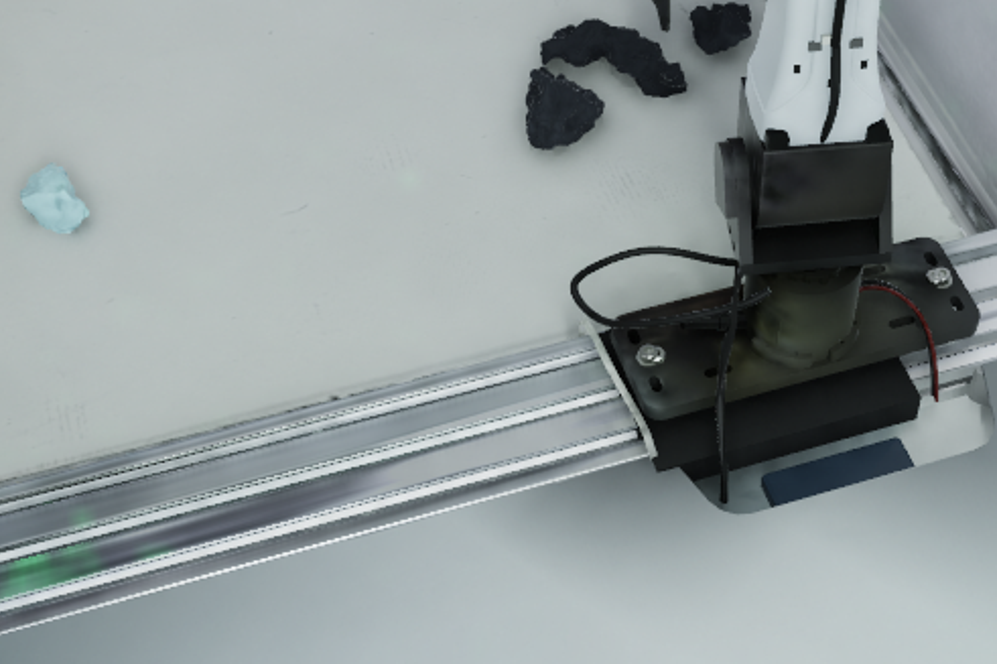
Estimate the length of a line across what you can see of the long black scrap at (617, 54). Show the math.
Physical size ≈ 9.3 cm
Edge pixels: (552, 35), (684, 75)
Size in the image = √((684 - 552)² + (75 - 35)²) = 138 px
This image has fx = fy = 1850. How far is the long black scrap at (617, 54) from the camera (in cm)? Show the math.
Distance = focal length × physical size / size in the image = 1850 × 9.3 / 138 = 124.7 cm
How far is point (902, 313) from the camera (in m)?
1.04
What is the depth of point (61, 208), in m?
1.12
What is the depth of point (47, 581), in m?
0.95
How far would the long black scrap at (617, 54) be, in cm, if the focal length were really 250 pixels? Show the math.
Distance = focal length × physical size / size in the image = 250 × 9.3 / 138 = 16.8 cm
